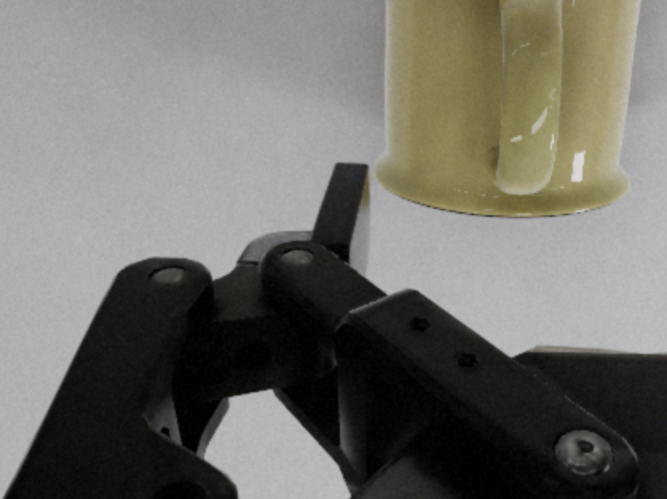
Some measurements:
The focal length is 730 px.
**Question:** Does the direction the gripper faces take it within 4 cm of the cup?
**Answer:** Yes.

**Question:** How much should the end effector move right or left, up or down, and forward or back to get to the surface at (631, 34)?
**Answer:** Right: 3.3 cm; up: 1.3 cm; forward: 8.8 cm.

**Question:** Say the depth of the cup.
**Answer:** 19.0 cm.

